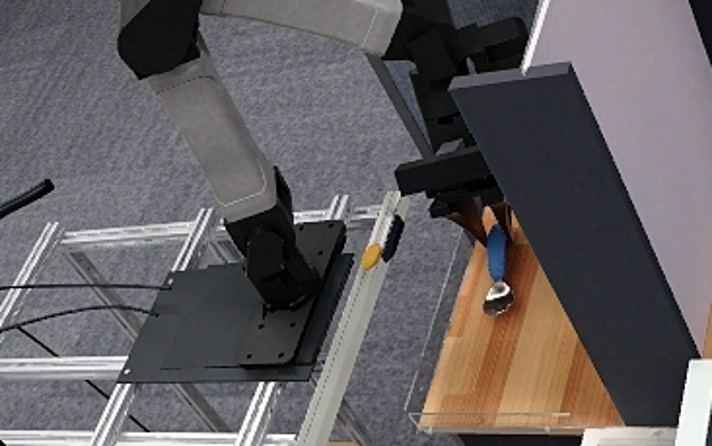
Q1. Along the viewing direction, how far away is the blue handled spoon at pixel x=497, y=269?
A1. Approximately 4.5ft

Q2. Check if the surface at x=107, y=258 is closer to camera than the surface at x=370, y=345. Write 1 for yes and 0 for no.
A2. 0

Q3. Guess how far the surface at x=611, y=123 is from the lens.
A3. Approximately 3.5ft

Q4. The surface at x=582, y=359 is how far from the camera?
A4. Approximately 4.2ft

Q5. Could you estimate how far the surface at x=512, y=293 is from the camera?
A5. Approximately 4.5ft

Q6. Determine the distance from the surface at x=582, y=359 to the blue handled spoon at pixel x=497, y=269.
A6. Approximately 0.5ft

